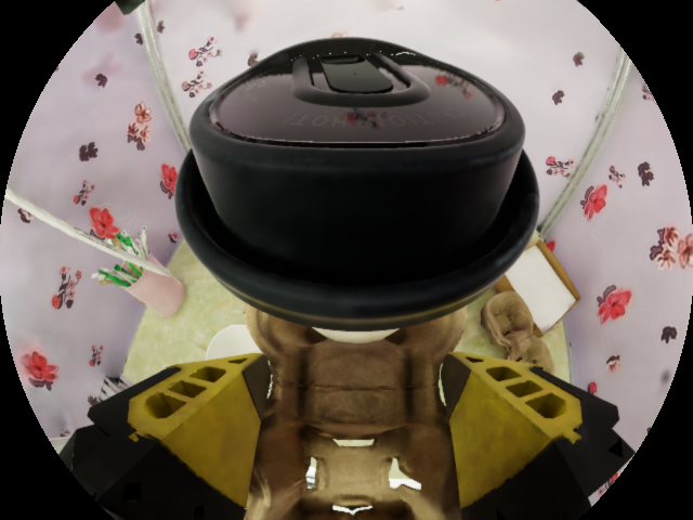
> 14 cm forward along the gripper axis — would that still leave it short of the wrapped straw at column 126, row 256?
Options: No | Yes
No
> For the wrapped straw at column 126, row 256, give the up-or-down offset from the gripper's boresight in the wrist image.
1.9 cm up.
> I'm aiming for the wrapped straw at column 126, row 256: left or right from here?
Options: right | left
left
